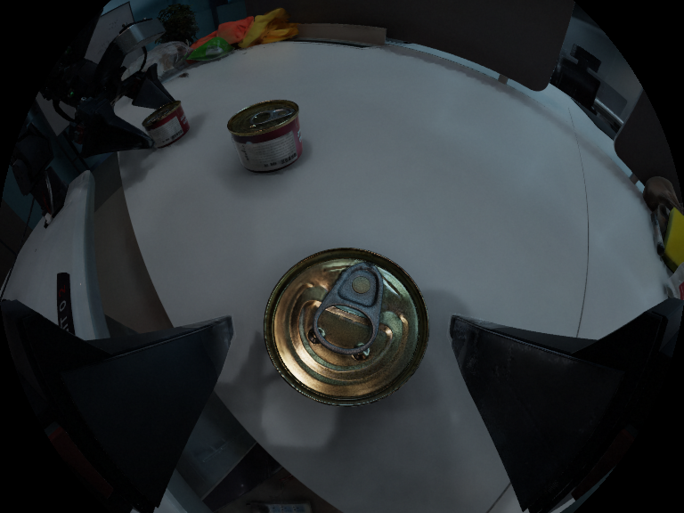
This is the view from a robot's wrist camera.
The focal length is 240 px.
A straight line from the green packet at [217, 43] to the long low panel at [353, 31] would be 41cm long.
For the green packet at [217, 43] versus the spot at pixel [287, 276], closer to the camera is the spot at pixel [287, 276].
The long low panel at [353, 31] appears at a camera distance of 47cm.
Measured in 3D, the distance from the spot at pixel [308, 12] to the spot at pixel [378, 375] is 98cm.
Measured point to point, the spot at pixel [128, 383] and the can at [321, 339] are 6cm apart.
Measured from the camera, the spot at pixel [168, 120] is 18cm away.
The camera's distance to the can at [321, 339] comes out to 7cm.
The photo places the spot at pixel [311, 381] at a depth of 7cm.
